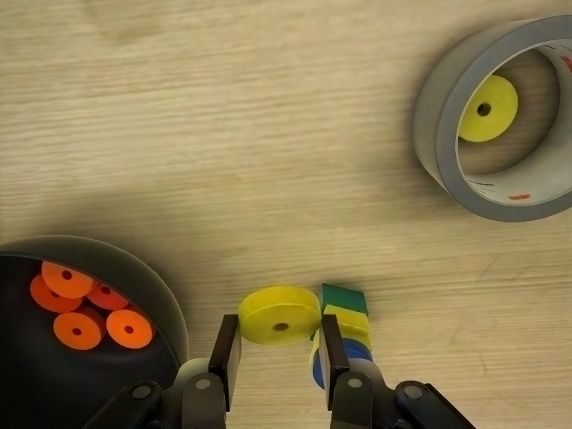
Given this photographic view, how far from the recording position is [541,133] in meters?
0.221

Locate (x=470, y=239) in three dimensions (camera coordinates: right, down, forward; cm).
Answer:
(12.4, 1.7, 25.1)

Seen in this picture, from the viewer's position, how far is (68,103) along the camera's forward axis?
0.750 ft

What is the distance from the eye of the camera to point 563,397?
0.996ft

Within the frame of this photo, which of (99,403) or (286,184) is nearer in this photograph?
(286,184)

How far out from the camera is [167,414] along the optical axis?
0.394 ft

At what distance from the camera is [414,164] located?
0.232 metres

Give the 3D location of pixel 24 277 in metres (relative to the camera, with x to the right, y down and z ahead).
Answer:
(-0.192, 0.046, 0.273)

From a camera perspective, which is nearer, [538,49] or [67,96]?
[538,49]

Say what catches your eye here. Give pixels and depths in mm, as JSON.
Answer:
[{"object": "yellow ring", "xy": [292, 315], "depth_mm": 157}, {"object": "green block", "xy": [336, 300], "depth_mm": 254}, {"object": "orange ring", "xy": [89, 328], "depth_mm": 283}]

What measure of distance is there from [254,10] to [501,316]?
0.874ft

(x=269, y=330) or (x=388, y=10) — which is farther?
(x=388, y=10)

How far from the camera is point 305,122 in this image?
226mm

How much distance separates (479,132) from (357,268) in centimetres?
11.7

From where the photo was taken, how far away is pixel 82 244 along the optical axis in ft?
0.727

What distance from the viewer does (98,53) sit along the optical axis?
8.50 inches

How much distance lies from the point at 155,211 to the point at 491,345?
0.270 meters

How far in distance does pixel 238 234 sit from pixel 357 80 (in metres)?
0.125
